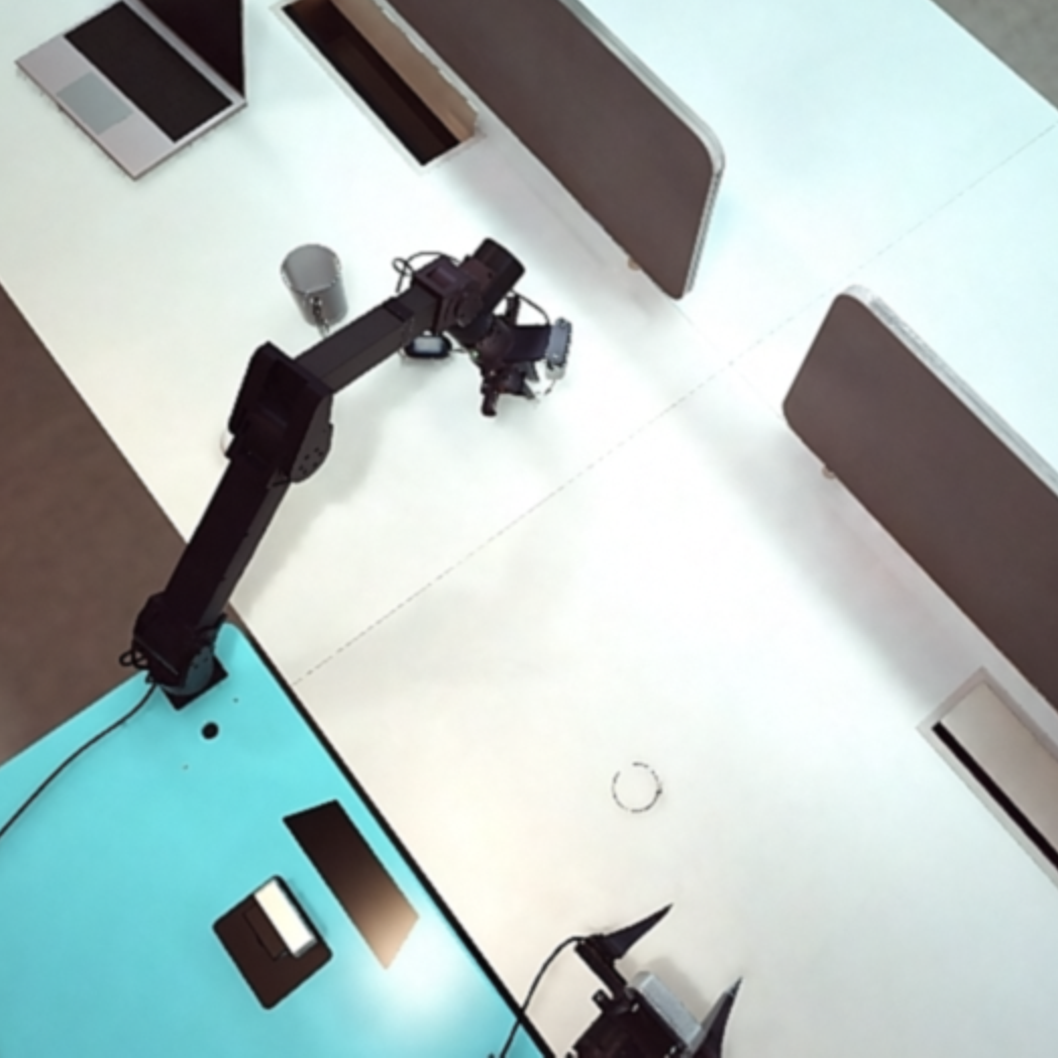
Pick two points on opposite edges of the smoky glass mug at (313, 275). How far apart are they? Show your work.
True size: about 11.1 cm
Opposite edges: (299, 246), (337, 323)
Apparent size = sqrt((337 - 299)^2 + (323 - 246)^2) = 86 px
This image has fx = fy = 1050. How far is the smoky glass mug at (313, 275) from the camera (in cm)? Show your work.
Depth = focal length * true size / apparent size = 1050 * 11.1 / 86 = 135.5 cm
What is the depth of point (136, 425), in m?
1.35
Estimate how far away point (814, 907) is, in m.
1.18
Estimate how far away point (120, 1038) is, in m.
1.09
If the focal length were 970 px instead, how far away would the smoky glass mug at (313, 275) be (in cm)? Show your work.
Depth = focal length * true size / apparent size = 970 * 11.1 / 86 = 125.2 cm
